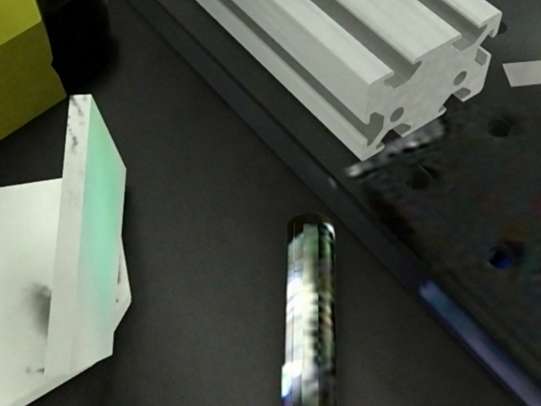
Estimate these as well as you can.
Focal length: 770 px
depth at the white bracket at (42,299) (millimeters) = 163
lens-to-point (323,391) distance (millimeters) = 143
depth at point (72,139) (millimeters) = 145
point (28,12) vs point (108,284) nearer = point (108,284)
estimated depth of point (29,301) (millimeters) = 163
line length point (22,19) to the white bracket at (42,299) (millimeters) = 65
